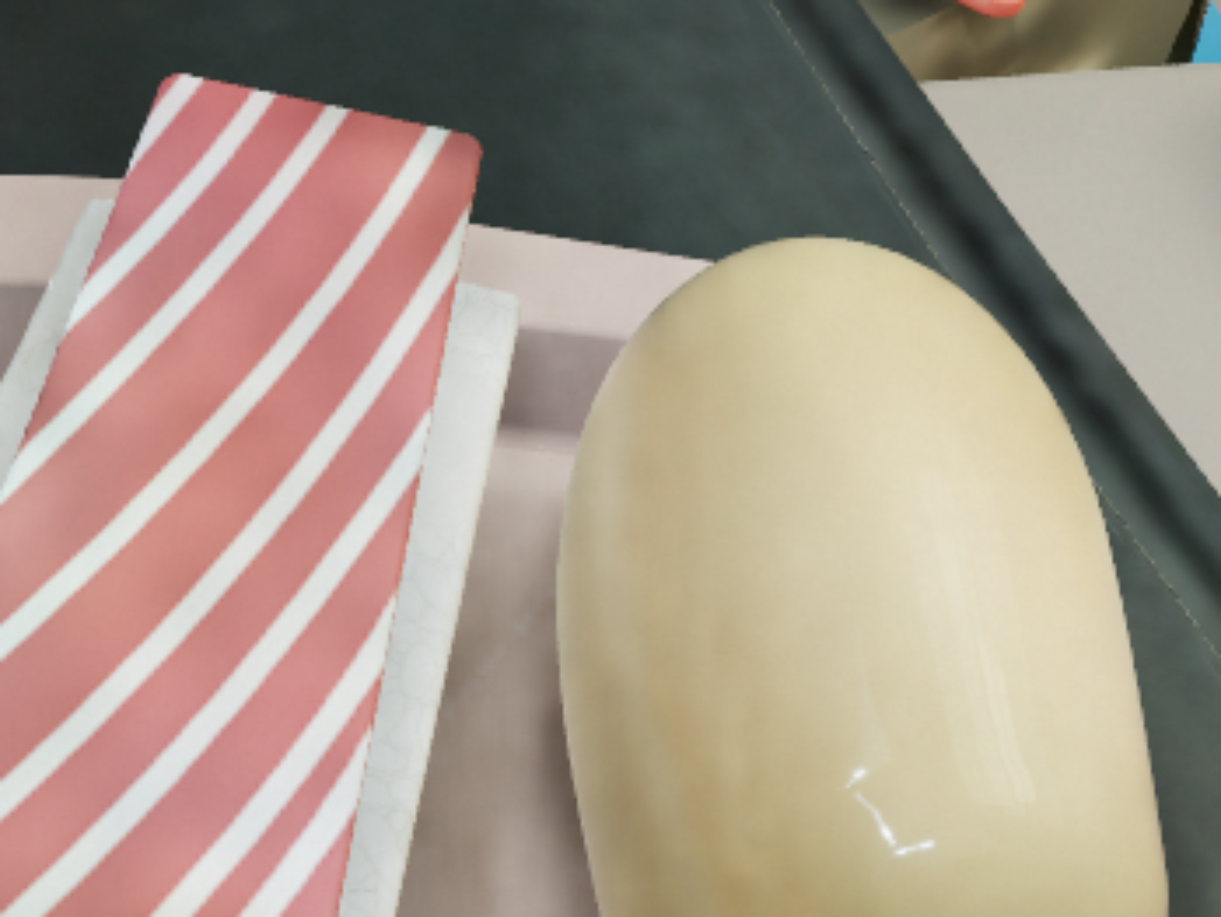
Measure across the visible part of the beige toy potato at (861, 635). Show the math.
Actual span ~ 3.9 cm
Opposite edges: (560, 678), (1122, 598)
Span in pixels = sqrt((1122 - 560)**2 + (678 - 598)**2) = 568 px
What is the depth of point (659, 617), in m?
0.15
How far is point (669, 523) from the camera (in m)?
0.15
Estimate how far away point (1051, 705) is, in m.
0.14
